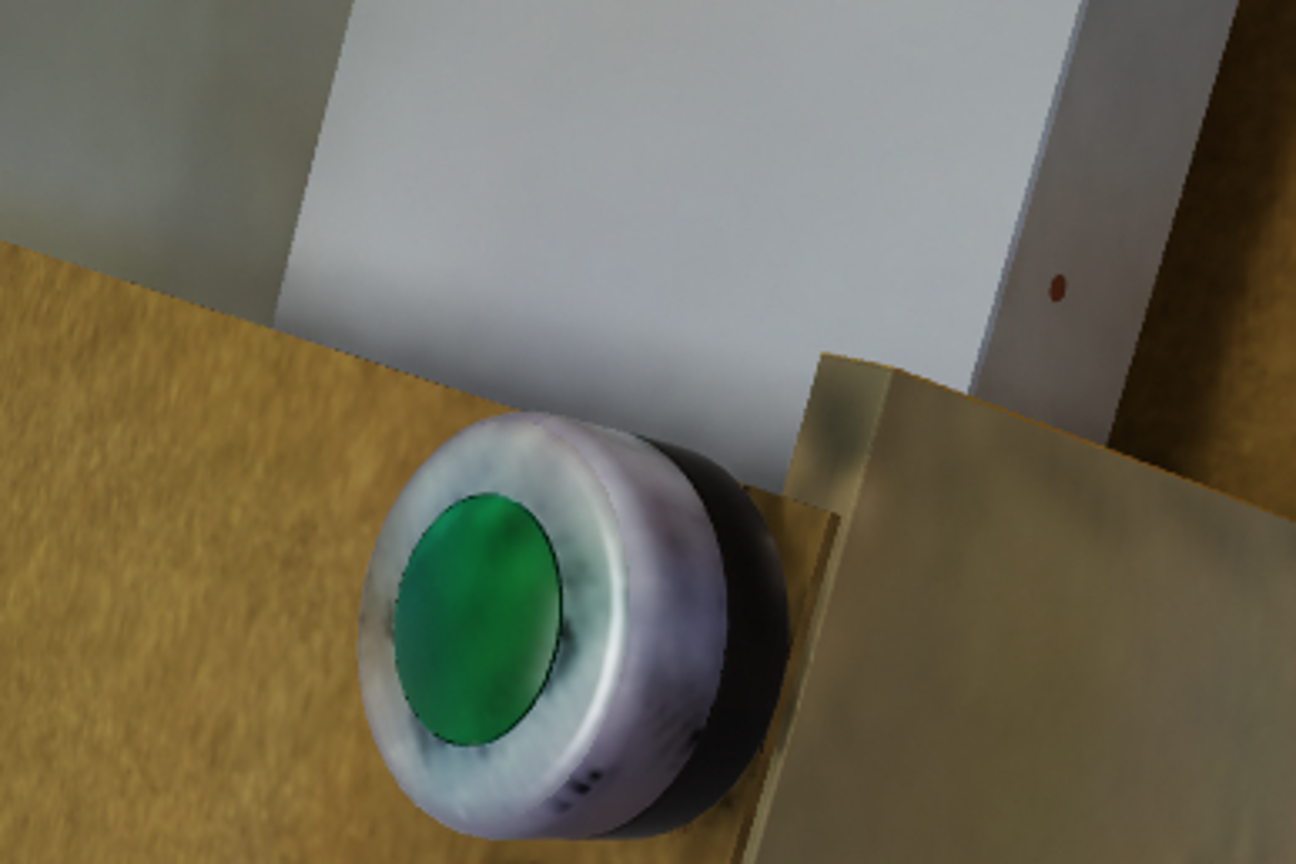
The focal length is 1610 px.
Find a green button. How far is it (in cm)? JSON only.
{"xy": [634, 751], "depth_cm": 24.2}
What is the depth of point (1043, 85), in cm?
37.4
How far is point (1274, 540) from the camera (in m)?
0.377
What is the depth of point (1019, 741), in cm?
31.8
